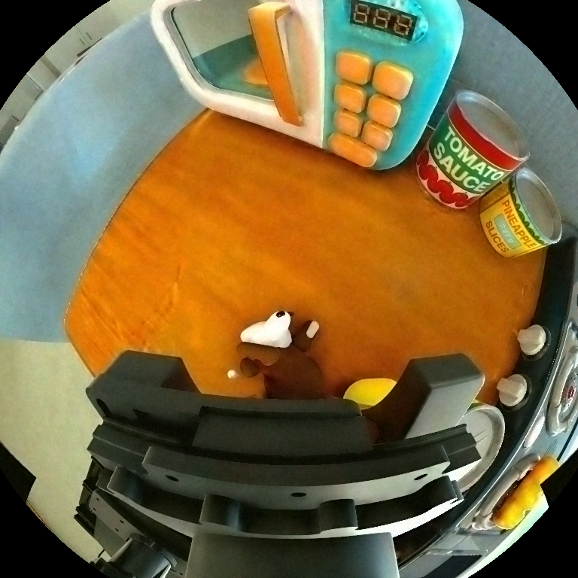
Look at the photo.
What's the depth to the tomato sauce can at [449, 160]? Answer: 0.122 metres
I need to know: is the surface at [497, 257] over 0.06 metres from the camera? Answer: yep
Please report the distance between the lens and the surface at [100, 193]. Answer: 0.226 metres
